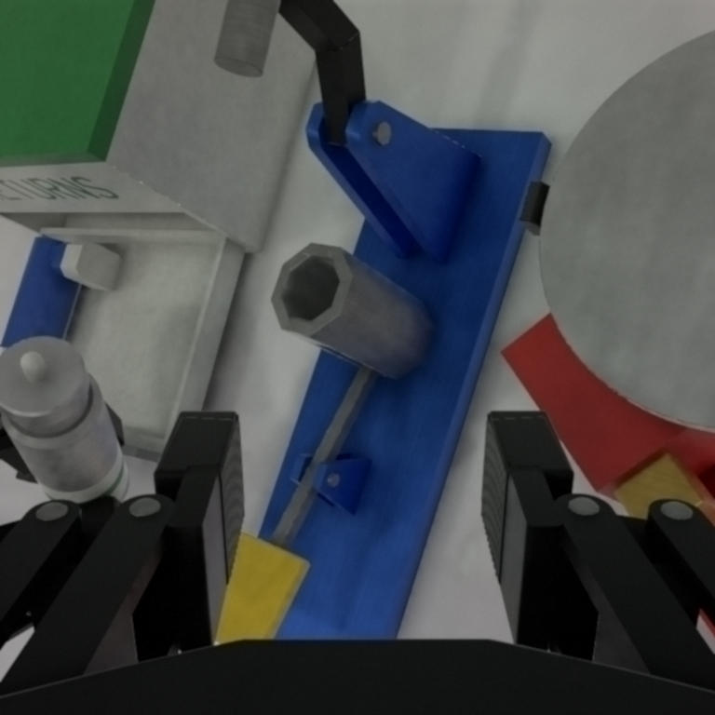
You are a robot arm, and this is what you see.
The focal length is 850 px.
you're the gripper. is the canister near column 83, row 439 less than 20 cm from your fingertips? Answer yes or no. yes
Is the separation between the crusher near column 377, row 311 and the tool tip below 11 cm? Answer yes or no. no
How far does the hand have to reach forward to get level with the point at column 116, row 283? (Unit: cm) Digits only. 35.1
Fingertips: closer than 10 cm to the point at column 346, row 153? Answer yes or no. no
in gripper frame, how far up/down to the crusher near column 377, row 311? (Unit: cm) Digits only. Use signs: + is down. 4.5
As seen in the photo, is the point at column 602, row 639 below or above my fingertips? below
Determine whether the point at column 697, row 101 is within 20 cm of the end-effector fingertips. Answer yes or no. yes
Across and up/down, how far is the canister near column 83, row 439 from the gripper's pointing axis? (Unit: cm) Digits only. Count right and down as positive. -6.2, 2.7
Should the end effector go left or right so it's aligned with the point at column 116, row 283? left
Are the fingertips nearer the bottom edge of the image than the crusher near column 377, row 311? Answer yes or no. yes
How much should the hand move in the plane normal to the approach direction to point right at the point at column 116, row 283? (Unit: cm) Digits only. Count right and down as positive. -13.7, 8.4
